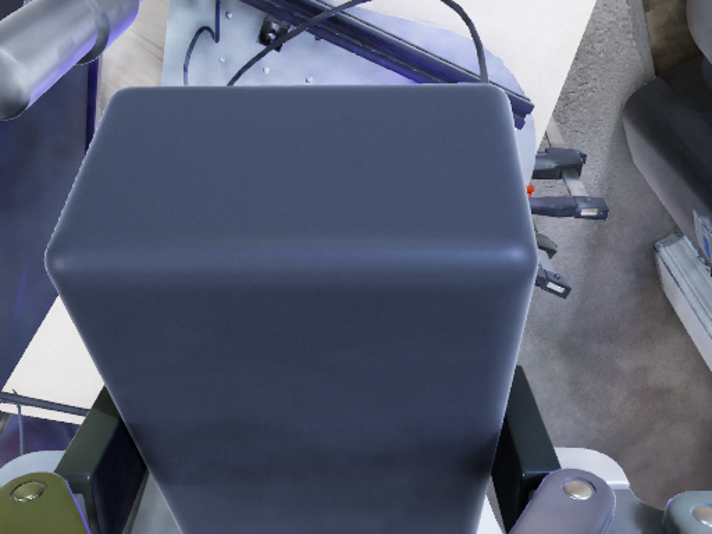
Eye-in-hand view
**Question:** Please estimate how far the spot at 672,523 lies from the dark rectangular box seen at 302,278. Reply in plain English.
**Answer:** Straight-line distance, the spot at 672,523 to the dark rectangular box seen at 302,278: 6.7 cm.

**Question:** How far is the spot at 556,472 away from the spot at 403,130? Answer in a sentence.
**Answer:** The spot at 403,130 lies at a distance from the spot at 556,472 of about 6.3 cm.

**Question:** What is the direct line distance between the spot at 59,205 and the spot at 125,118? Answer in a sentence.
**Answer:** A string stretched from the spot at 59,205 to the spot at 125,118 would measure 57.4 cm.

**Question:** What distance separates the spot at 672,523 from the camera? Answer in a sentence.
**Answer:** The distance between the lens and the spot at 672,523 is 11.2 cm.

